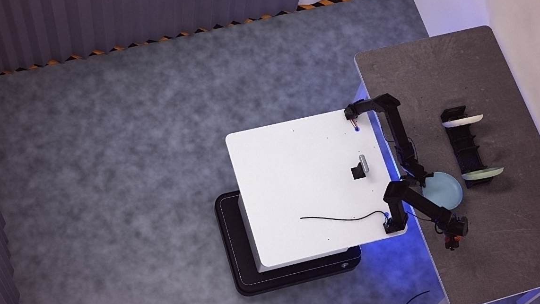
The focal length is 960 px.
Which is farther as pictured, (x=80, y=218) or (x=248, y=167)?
(x=80, y=218)

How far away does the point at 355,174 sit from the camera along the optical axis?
4579mm

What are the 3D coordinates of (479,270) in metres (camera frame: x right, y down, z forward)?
(0.976, 0.550, 4.455)

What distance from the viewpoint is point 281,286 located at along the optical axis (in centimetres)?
500.5

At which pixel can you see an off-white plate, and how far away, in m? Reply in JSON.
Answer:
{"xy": [480, 117], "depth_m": 4.580}

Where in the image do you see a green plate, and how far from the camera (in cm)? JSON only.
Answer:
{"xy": [483, 172], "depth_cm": 444.7}

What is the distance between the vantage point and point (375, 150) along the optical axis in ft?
15.244

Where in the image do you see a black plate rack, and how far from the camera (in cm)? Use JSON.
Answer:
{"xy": [465, 137], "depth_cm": 463.9}

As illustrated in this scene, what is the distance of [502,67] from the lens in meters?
4.914

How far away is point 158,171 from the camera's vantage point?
5299 millimetres

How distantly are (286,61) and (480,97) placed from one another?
1303 millimetres

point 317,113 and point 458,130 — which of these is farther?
point 317,113

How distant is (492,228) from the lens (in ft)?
14.919

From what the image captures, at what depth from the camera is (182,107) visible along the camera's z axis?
5.472 m

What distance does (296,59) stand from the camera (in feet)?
18.633

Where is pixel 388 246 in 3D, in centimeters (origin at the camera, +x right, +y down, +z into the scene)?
(65.1, 52.0, 526.5)

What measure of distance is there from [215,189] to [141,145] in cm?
48.6

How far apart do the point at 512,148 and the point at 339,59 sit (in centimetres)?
136.2

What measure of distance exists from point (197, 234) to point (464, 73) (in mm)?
1649

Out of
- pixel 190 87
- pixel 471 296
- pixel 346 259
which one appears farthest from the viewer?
pixel 190 87
